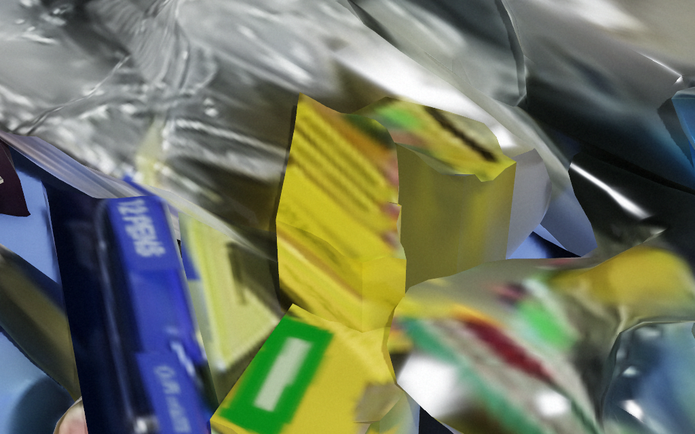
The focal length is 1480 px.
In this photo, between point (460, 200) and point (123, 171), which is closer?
point (460, 200)

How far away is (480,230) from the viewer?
0.672 meters

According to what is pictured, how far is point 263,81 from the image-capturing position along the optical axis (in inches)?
26.96

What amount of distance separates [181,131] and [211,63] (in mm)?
36

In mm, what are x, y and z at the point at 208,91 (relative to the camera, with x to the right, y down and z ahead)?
(-64, -58, 682)

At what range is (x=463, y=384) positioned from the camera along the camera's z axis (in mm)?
607

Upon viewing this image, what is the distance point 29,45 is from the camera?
74.1cm

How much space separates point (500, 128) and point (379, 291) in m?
0.119

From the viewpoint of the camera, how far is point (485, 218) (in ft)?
2.192

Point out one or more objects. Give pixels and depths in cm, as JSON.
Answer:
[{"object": "yellow packaging", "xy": [356, 241], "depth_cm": 61.0}, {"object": "long dark blue box", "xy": [118, 277], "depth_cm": 67.5}]

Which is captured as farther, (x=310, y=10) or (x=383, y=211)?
(x=310, y=10)

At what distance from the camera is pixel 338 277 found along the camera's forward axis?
62.2 centimetres

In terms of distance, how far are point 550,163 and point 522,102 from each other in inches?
1.83

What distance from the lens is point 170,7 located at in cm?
70.9

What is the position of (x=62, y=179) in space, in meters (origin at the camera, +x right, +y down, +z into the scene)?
(-0.145, -0.019, 0.757)

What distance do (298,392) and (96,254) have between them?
126 millimetres

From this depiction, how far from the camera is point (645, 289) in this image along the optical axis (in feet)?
2.061

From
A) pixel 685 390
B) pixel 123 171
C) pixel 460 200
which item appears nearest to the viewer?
pixel 685 390
